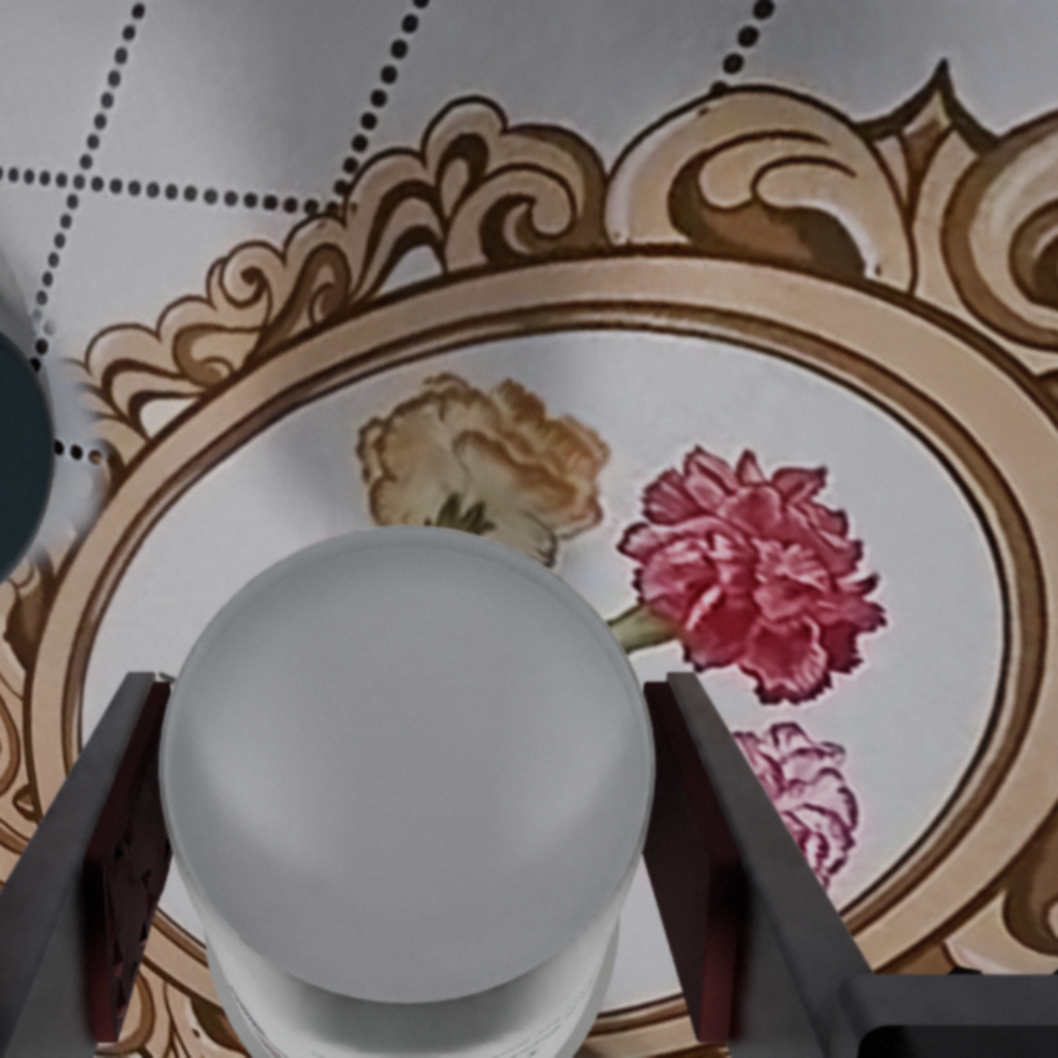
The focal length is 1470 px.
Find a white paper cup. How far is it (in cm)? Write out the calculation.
Position in the image: (312, 752)
Edge pixels: (160, 791), (654, 791)
Size in pixels = 654 − 160 = 494 px
Actual size ≈ 5.3 cm
Depth = focal length × actual size / size in pixels = 1470 × 5.3 / 494 = 15.8 cm
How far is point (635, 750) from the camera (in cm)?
15.9
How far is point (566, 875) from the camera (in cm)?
15.4
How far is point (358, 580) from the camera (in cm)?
16.7
